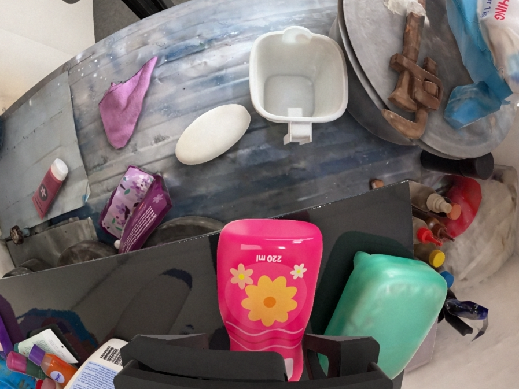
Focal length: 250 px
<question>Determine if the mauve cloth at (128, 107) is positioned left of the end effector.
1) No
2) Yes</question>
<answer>2</answer>
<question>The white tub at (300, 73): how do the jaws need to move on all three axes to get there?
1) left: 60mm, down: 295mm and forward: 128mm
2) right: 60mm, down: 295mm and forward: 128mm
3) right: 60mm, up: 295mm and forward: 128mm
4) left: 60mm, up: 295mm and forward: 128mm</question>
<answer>3</answer>
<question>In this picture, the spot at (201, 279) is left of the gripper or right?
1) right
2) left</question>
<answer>2</answer>
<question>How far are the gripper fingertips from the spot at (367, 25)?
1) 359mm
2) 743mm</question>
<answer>1</answer>
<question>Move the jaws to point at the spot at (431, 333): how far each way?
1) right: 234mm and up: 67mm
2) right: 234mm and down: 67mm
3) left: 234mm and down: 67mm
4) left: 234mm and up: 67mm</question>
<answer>2</answer>
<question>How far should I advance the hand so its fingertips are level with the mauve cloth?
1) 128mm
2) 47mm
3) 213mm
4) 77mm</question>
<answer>3</answer>
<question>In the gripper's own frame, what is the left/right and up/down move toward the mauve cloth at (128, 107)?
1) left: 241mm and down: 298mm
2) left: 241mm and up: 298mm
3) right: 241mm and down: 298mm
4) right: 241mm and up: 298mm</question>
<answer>2</answer>
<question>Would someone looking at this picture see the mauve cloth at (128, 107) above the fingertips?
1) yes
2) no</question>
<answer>1</answer>
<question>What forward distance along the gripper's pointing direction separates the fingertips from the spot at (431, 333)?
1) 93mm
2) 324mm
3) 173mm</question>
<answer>1</answer>
